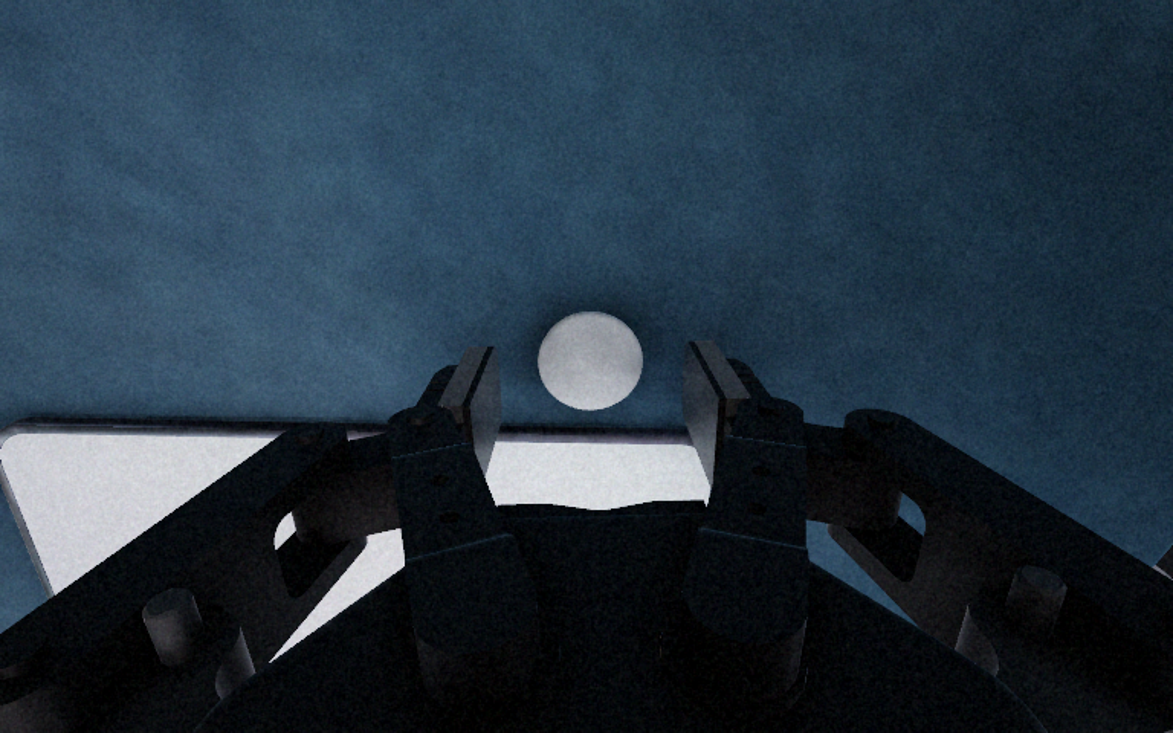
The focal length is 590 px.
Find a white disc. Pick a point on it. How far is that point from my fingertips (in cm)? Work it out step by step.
Where the fingertips would meet: pixel (592, 384), depth ≈ 15.2 cm
White disc: pixel (594, 353), depth ≈ 15.9 cm
Forward = object depth - fingertip depth = 15.9 - 15.2 = 0.7 cm
Right of the fingertips ≈ 0.1 cm
Down from the fingertips ≈ -0.8 cm
Straight-line distance = √(forward² + right² + down²) = √(0.7² + 0.1² + (-0.8)²) = 1.1 cm
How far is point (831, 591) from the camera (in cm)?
7.0
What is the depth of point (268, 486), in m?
0.091
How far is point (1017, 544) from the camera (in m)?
0.075
